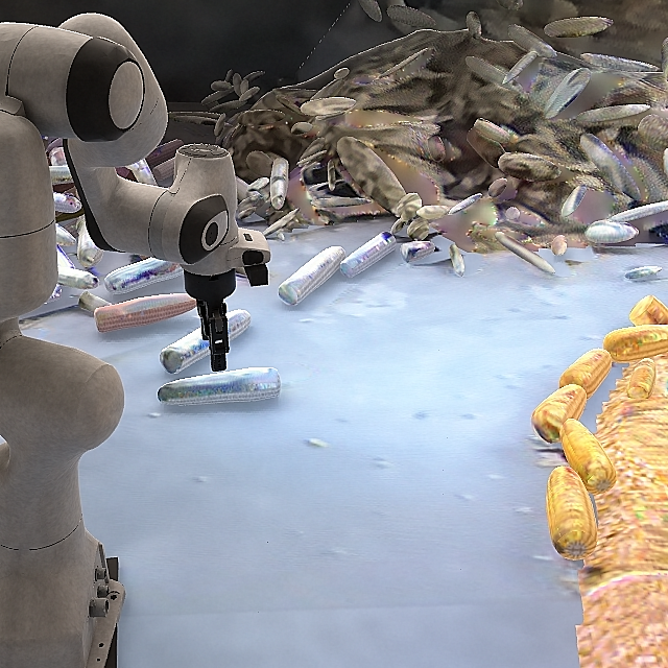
I'd like the distance from the camera to the surface at 352,73. (Unit: m) Number only. 2.43
So how far away from us is the loose white cob at pixel 265,387 in this picture? (Unit: m) Number only. 1.77
From the loose pink cob at pixel 124,319, how far is the surface at 98,638? (Unit: m) Number only. 0.68
